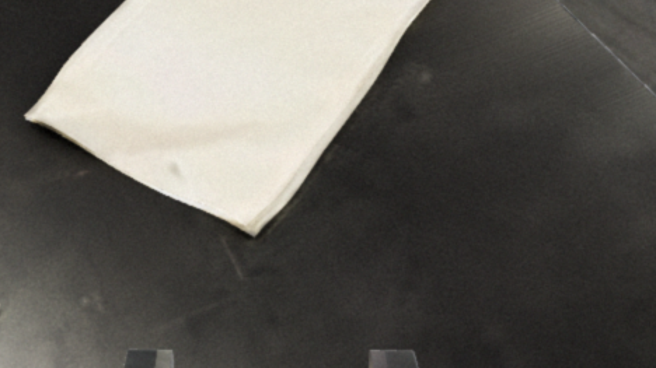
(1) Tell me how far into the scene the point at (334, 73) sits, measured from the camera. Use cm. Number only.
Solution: 48.4
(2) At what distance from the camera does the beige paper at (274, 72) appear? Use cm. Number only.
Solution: 48.3
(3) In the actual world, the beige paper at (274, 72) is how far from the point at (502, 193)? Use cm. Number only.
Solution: 10.1
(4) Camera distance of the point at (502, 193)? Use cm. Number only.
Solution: 45.5
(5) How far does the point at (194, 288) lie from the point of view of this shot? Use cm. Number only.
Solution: 42.7
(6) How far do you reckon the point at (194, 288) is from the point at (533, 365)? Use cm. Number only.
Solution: 11.8
